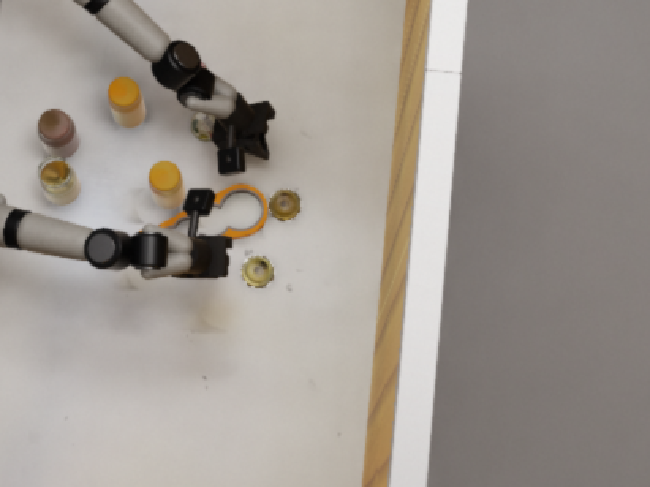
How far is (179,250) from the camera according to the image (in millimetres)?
2754

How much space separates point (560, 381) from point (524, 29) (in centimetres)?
79.5

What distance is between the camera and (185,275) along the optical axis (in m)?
2.82

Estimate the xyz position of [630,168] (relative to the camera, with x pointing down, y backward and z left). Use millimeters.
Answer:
(-166, -3843, -674)

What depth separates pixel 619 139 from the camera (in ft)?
12.65

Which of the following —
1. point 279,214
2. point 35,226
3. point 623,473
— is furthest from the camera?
point 623,473

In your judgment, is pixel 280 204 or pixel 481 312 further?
pixel 481 312

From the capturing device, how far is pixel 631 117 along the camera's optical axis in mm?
3866

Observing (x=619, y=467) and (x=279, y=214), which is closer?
(x=279, y=214)

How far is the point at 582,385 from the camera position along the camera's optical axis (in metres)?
3.74

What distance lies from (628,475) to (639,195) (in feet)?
2.02

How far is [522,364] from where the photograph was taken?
374.7 cm

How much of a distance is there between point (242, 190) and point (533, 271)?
977 millimetres

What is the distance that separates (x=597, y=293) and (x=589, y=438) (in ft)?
1.04

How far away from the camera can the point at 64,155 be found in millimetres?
3023

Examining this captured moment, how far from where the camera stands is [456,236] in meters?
3.80

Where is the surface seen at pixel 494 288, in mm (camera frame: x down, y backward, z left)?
(98, -3779, -366)

